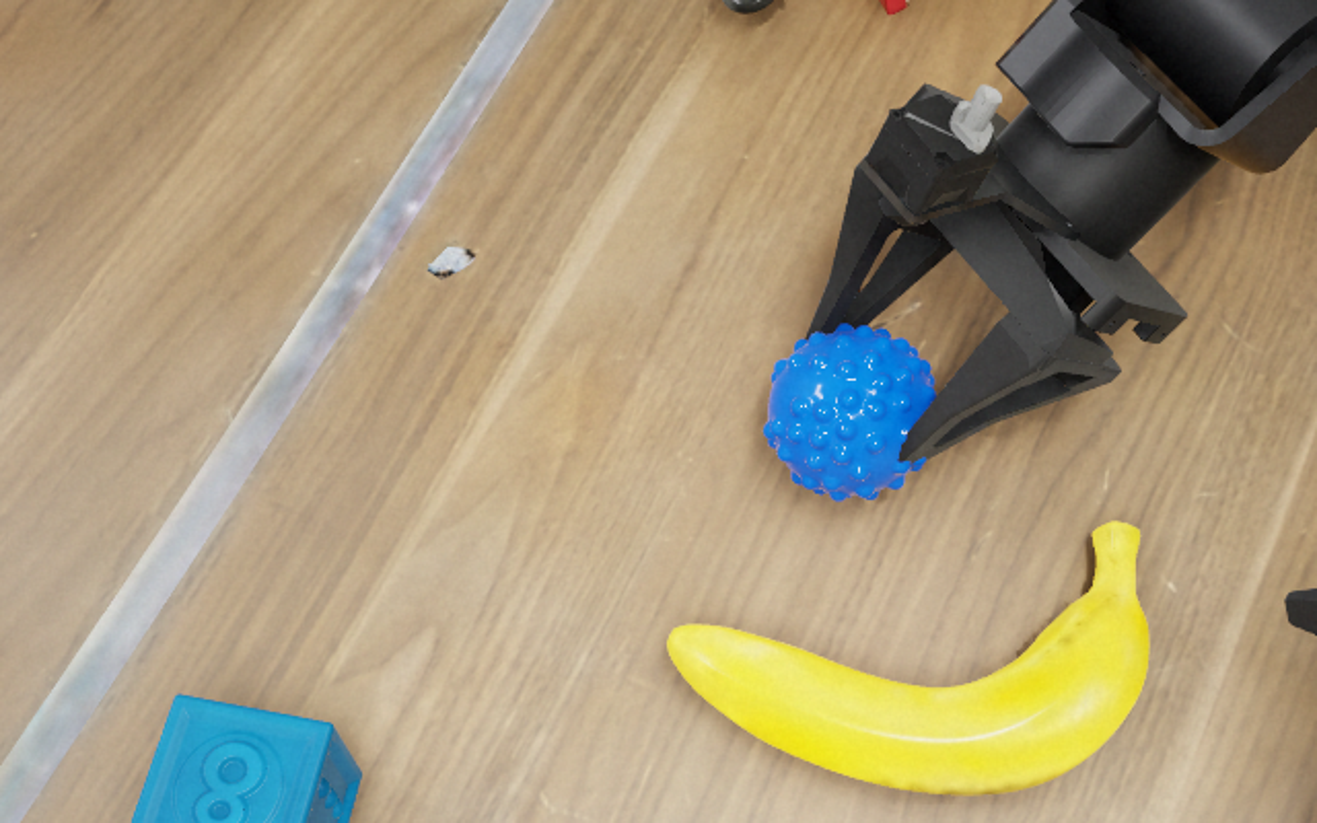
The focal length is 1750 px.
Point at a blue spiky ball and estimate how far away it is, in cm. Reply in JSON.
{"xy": [875, 389], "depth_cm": 58.7}
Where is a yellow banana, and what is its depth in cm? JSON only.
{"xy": [1069, 667], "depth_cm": 57.4}
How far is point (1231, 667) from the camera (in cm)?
61.2
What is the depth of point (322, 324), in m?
0.690
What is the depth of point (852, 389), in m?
0.586
